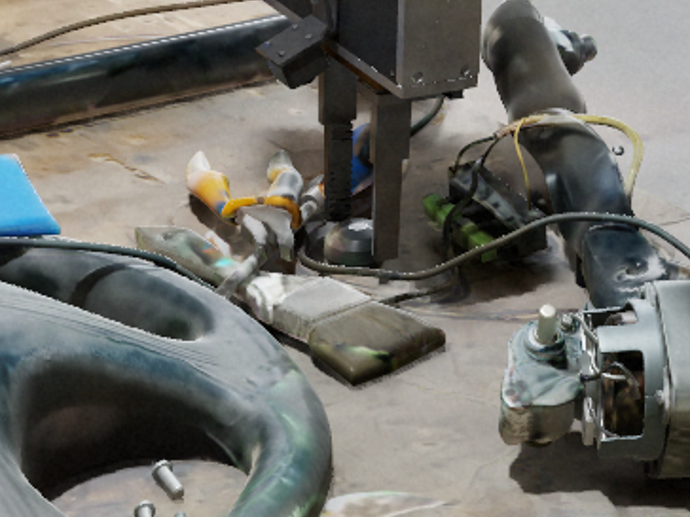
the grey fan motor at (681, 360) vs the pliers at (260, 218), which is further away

the pliers

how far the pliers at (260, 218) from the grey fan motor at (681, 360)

0.30 m

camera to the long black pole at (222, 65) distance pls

1.72 m

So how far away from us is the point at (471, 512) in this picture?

1.28 m

